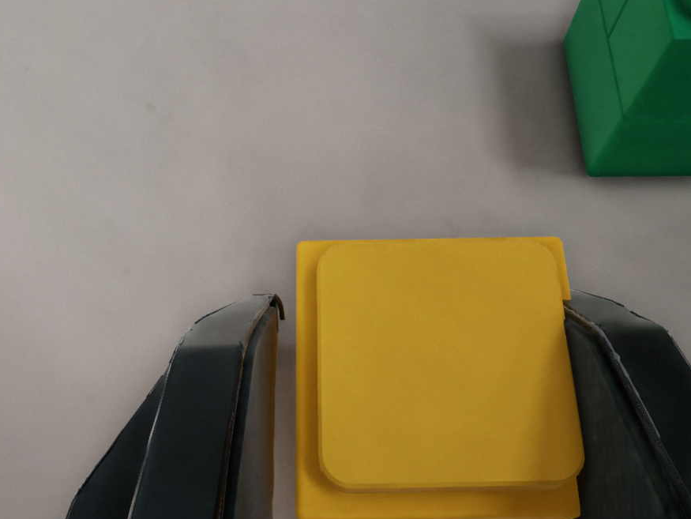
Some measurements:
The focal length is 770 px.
Q: Depth ordering question: the spot at 257,231 in front of the yellow block at 433,402 relative to the camera? Write 1 for yes and 0 for no.
A: 0
Q: The spot at 432,120 is how far from the camera? Use millimeters. Digits only.
A: 146
Q: Given the spot at 381,372 and the spot at 603,10, return the one farther from the camera.
A: spot at 603,10
Q: Judge whether the spot at 364,100 lies more than 69 millimetres away from the camera. Write 1 for yes and 0 for no.
A: 1
Q: The spot at 197,68 is it farther from camera than the spot at 466,464? Write 1 for yes and 0 for no.
A: 1
Q: How far are the spot at 257,231 and the spot at 197,68 from each other? Use millimeters. Digits only.
A: 37
